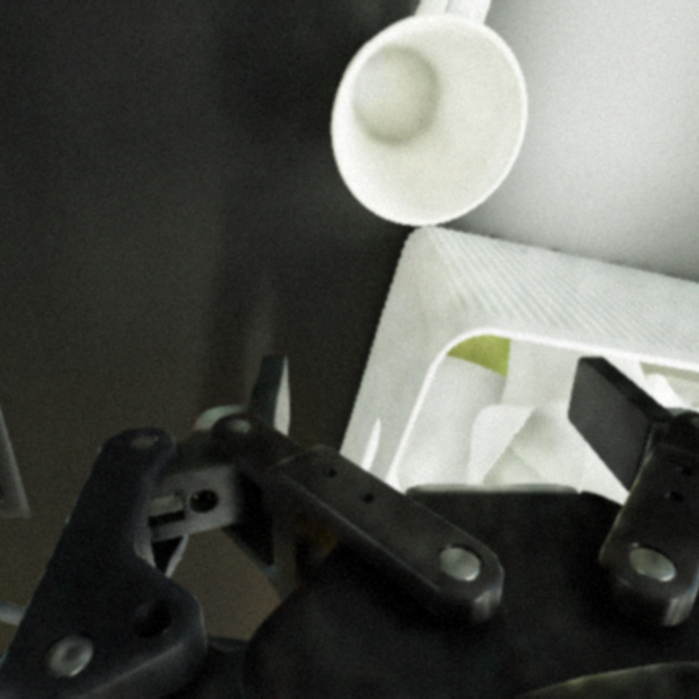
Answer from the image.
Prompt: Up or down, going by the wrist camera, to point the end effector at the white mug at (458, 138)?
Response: Camera frame says up.

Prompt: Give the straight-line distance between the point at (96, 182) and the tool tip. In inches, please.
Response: About 10.4 inches straight-line.

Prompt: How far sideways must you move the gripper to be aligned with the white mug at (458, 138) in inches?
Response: 1.5 inches to the right, approximately.

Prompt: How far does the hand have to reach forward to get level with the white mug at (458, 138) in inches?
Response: Still 5.8 inches.

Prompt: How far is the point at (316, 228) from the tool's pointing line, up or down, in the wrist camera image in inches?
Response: Moving 0.3 inches up aligns it.

